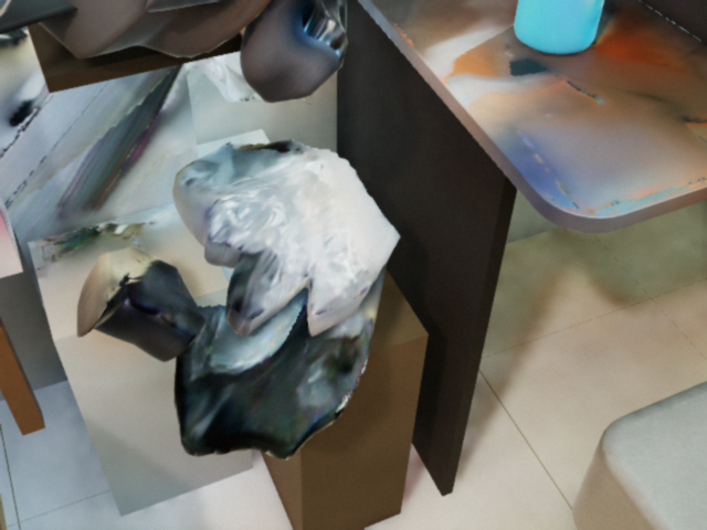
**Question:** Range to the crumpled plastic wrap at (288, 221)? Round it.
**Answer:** Approximately 94 centimetres.

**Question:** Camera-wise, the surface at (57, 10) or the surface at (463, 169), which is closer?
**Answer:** The surface at (57, 10).

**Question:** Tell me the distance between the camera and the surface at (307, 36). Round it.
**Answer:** Approximately 69 centimetres.

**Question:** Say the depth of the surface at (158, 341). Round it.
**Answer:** Approximately 92 centimetres.

